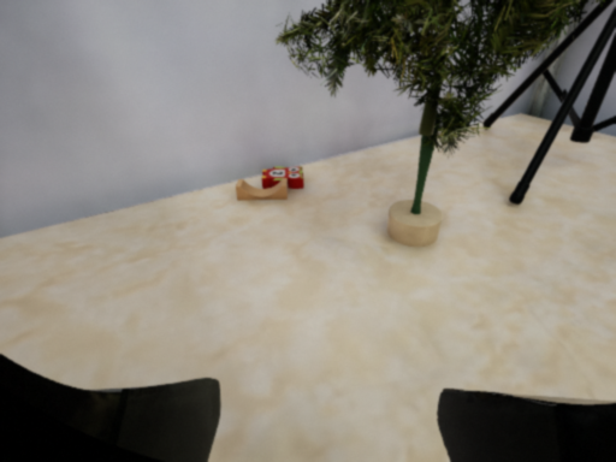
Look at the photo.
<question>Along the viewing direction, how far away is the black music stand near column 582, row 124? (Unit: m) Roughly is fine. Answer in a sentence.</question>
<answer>The distance from the camera to the black music stand near column 582, row 124 is 0.54 meters.</answer>
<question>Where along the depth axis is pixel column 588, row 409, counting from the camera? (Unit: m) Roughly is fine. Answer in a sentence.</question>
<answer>Looking through the camera, pixel column 588, row 409 is about 0.06 meters away.</answer>
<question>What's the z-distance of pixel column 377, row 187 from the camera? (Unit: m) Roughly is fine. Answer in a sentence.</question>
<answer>Along the camera's viewing axis, pixel column 377, row 187 is 0.54 meters out.</answer>
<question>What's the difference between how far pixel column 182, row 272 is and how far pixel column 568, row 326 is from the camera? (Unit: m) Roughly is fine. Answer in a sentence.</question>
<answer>Pixel column 182, row 272 is farther from the camera than pixel column 568, row 326 by 0.07 meters.</answer>
